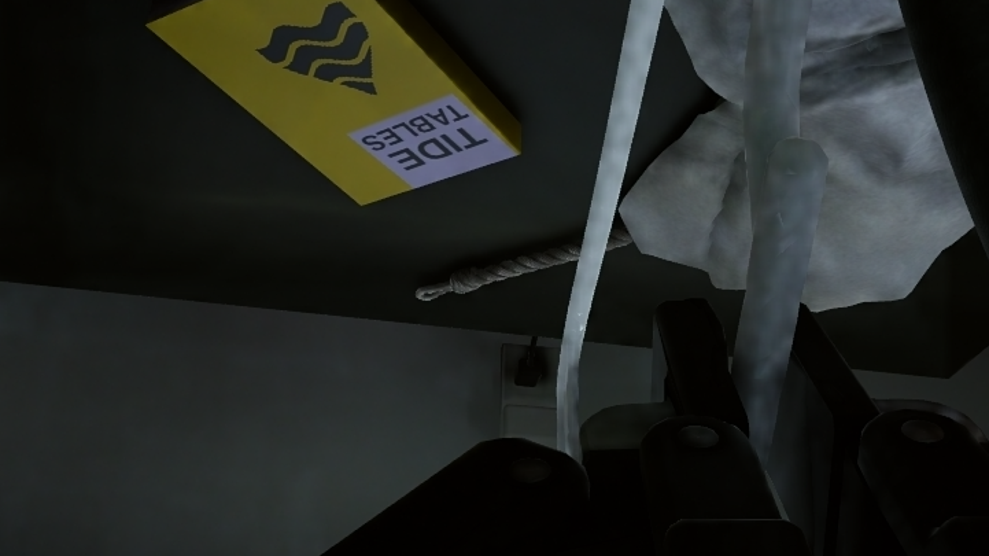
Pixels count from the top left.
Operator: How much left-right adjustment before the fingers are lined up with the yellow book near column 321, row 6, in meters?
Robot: Looks like 0.114 m left.
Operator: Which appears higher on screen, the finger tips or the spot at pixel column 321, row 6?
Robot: In the image, the spot at pixel column 321, row 6 appears higher than the finger tips.
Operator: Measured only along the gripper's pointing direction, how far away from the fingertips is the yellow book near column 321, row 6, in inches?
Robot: 15.2 in along the approach axis.
